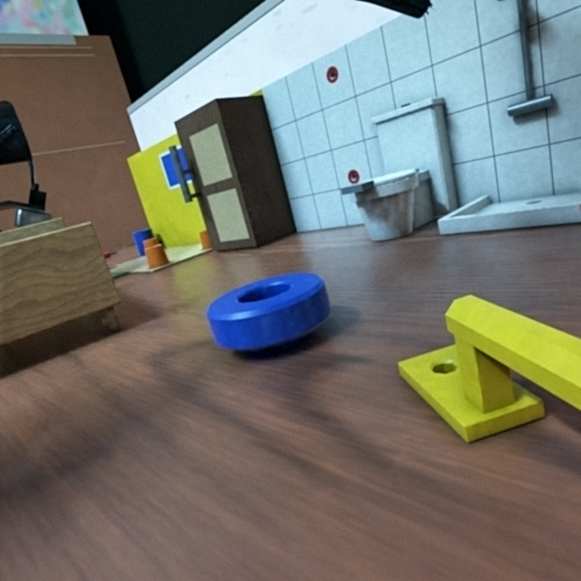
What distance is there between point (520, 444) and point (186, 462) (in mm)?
94

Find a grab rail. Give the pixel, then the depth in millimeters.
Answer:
(483, 380), 106 millimeters

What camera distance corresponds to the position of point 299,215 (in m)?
0.570

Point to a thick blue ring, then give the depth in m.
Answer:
(253, 323), 0.179 m

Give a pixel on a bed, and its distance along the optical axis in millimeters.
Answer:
(71, 276), 284 millimeters

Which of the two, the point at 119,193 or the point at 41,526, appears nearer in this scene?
the point at 41,526

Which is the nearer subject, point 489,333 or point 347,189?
point 489,333

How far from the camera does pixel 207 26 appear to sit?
1202 millimetres

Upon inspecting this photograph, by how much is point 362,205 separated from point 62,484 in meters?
0.307

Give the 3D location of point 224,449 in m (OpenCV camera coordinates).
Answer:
(-0.021, 0.050, 0.132)

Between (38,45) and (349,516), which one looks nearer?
(349,516)

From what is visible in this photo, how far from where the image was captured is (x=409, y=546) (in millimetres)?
84

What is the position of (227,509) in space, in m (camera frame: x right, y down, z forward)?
(-0.016, 0.056, 0.107)

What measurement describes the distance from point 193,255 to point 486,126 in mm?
409

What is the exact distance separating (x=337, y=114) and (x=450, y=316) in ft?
1.380

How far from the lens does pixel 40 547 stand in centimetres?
11.1

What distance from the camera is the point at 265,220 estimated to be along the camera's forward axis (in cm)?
54.4

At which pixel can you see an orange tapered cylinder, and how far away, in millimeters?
[156,255], 585 millimeters

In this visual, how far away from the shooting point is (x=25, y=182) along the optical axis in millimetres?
1107

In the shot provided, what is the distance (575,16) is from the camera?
1.016 feet

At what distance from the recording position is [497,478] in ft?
0.309
